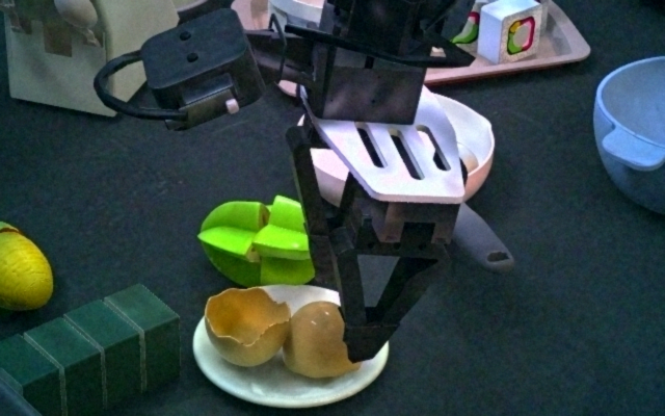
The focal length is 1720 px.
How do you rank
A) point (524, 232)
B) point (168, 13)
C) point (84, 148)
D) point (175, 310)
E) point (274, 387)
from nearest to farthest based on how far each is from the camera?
point (274, 387) < point (175, 310) < point (524, 232) < point (84, 148) < point (168, 13)

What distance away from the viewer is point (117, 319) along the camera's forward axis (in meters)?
0.845

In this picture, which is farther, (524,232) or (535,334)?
(524,232)

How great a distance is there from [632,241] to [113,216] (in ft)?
0.977

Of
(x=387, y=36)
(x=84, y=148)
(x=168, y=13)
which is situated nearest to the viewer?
(x=387, y=36)

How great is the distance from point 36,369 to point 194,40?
0.575 ft

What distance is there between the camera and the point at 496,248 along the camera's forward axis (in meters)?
0.906

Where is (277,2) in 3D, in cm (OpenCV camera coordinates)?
(-3.5, -13.2, 110.6)

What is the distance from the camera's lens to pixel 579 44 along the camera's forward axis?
116.4 centimetres

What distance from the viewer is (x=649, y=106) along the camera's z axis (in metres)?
1.071

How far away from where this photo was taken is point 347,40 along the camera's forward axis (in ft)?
2.484

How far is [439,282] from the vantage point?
94.7 centimetres

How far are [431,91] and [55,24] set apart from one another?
0.814 ft

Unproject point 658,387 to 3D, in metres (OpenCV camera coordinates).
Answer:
(0.165, 0.091, 0.876)

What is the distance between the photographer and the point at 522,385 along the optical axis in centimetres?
87.4

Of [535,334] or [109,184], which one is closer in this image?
[535,334]

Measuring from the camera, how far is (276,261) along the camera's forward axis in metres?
0.920

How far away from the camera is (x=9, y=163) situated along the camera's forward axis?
103.7 centimetres

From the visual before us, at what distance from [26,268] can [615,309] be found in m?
0.314

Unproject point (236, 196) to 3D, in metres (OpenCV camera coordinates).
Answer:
(-0.057, -0.007, 1.015)

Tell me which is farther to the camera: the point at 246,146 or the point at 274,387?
the point at 246,146

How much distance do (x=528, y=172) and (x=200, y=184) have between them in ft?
0.653

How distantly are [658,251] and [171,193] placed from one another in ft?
0.930
